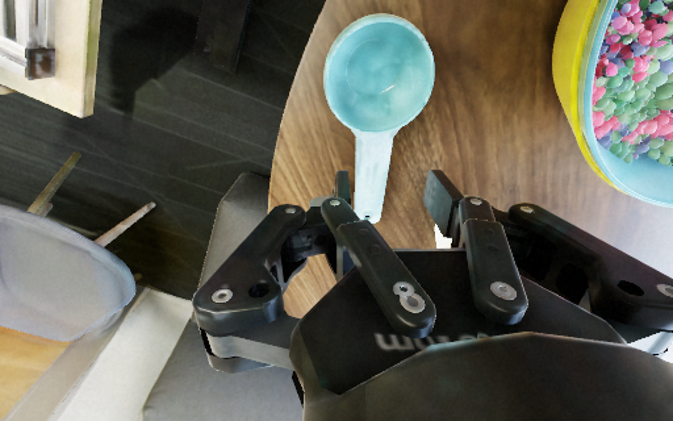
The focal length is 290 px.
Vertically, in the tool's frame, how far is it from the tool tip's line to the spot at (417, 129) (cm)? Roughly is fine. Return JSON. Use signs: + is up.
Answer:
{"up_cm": 2}
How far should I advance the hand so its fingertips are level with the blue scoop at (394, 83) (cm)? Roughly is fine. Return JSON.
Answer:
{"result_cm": 5}
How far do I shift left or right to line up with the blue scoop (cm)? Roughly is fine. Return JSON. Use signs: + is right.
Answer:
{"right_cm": 1}
